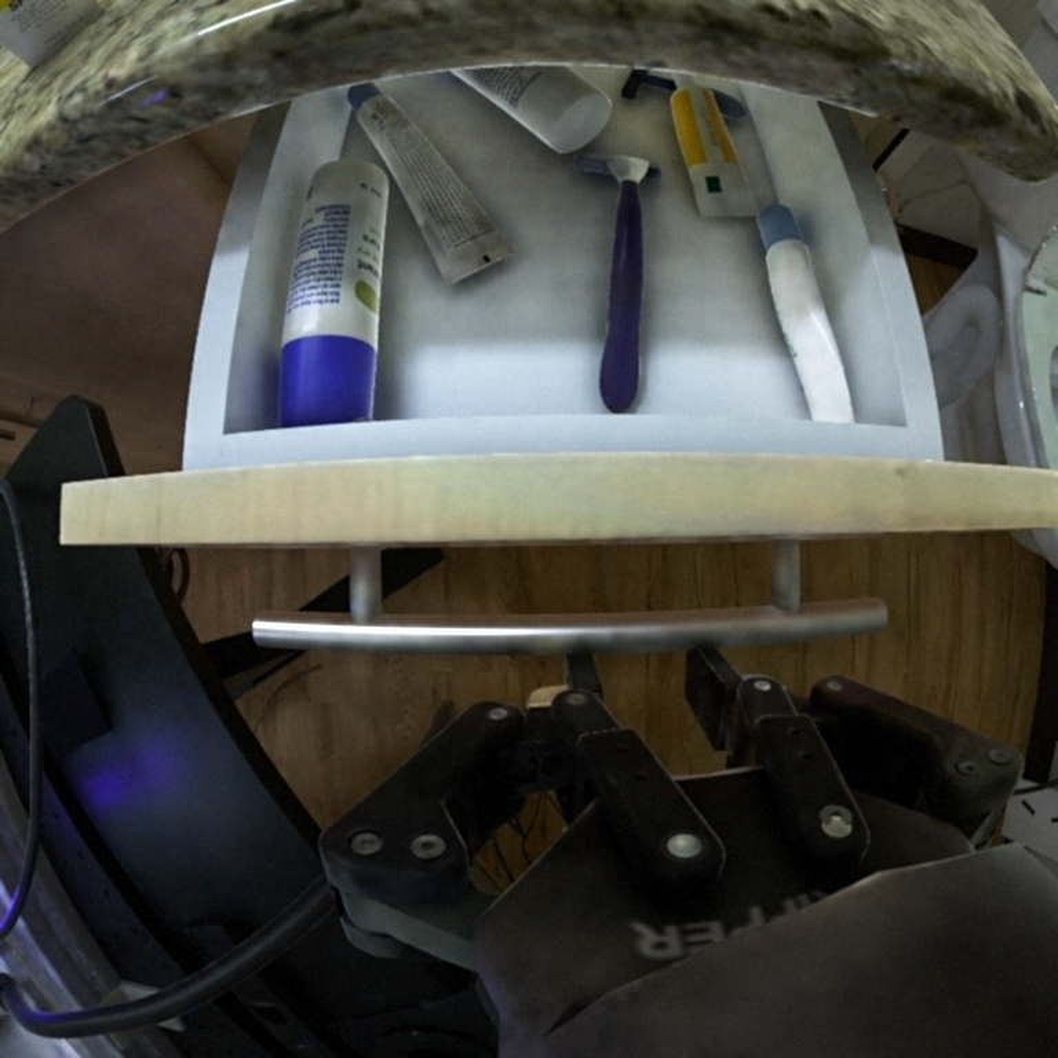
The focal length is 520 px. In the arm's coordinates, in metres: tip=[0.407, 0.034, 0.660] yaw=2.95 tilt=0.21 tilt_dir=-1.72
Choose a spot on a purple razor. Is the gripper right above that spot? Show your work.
Purple razor: at (630, 263)
Where the gripper would land: (559, 572)
Error right in the picture ≈ 0.004 m
Error up in the picture ≈ 0.142 m
Picture right, in the arm's axes = (cos(yaw), sin(yaw)) = (cos(2.95), sin(2.95)) = (-0.982, 0.190)
Picture up, in the arm's axes = (-sin(yaw), cos(yaw)) = (-0.190, -0.982)
Move = error right × picture right + error up × picture up = 0.004 × (-0.982, 0.190) + 0.142 × (-0.190, -0.982) = (-0.031, -0.139) m
Target = tip + move = (0.407, 0.034) + (-0.031, -0.139) = (0.376, -0.105) m
Length of the move = √((-0.031)² + (-0.139)²) = 0.142 m
Lined up (within 0.02 m)? 0.142 ≥ 0.02, so no
